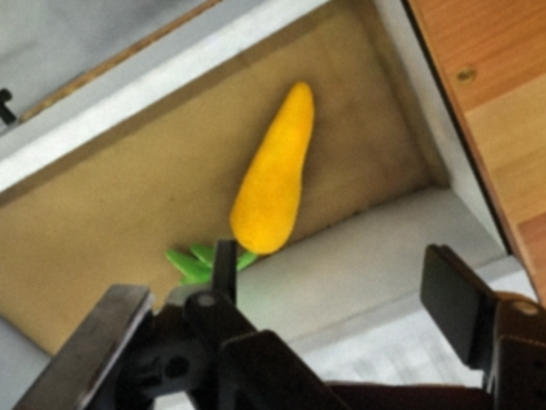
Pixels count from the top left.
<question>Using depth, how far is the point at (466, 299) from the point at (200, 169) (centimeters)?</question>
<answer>19.2 cm</answer>
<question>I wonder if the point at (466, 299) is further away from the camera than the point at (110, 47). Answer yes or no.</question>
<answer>no</answer>
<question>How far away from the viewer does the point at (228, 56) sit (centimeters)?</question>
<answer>19.1 cm</answer>
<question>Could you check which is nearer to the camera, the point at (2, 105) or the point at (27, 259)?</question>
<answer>the point at (27, 259)</answer>
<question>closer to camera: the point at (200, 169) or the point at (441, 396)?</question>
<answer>the point at (441, 396)</answer>
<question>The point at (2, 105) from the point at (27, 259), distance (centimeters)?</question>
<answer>36.0 cm</answer>
